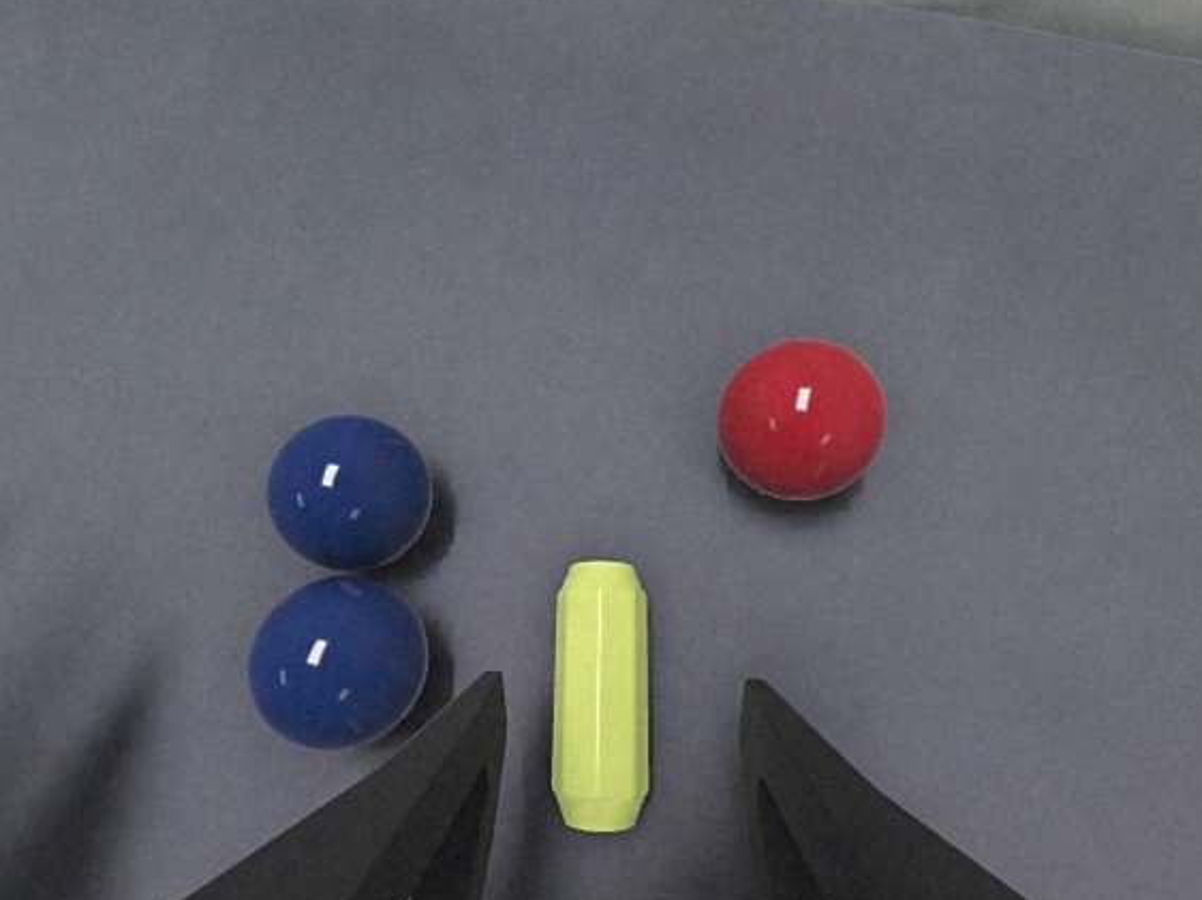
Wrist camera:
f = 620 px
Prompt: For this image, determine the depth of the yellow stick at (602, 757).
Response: 11.7 cm

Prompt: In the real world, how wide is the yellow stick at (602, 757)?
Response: 1.9 cm

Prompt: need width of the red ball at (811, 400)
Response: 3.3 cm

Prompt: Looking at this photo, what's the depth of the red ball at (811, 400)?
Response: 11.8 cm

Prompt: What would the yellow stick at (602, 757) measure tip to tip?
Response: 5.1 cm

